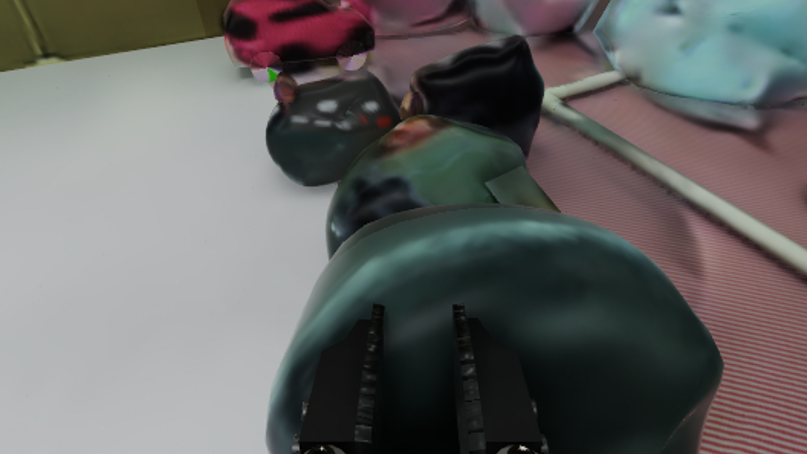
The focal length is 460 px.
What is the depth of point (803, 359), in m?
0.390
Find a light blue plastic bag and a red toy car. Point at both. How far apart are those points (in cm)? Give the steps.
Light blue plastic bag: at (677, 2), depth ≈ 69.3 cm
Red toy car: at (292, 22), depth ≈ 74.4 cm
Offset across the image ≈ 58.9 cm
Depth offset = 74.4 - 69.3 = 5.1 cm
Straight-line distance = sqrt(offset across the image^2 + depth offset^2) = sqrt(58.9^2 + 5.1^2) = 59.1 cm
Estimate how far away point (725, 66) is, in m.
0.697
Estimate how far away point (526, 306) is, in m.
0.132
